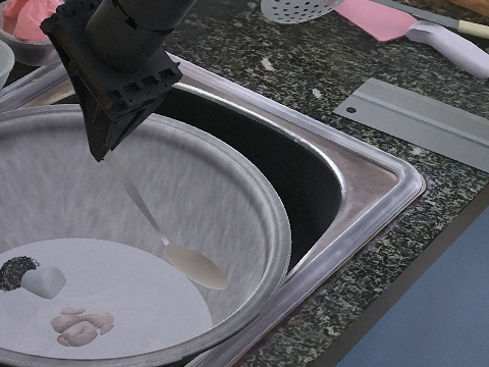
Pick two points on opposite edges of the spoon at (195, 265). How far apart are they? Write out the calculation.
Physical span ~ 5.9 cm
Endpoints: (168, 247), (227, 287)
Apparent span = sqrt((227 - 168)**2 + (287 - 247)**2) = 71 px
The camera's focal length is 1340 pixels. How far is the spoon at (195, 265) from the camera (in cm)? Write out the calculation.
Depth = focal length * physical span / apparent span = 1340 * 5.9 / 71 = 111.4 cm
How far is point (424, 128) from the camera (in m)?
1.303
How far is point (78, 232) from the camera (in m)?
1.292
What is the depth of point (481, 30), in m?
1.446
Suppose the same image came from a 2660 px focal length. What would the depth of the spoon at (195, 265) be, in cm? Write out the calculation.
Depth = focal length * physical span / apparent span = 2660 * 5.9 / 71 = 221.0 cm
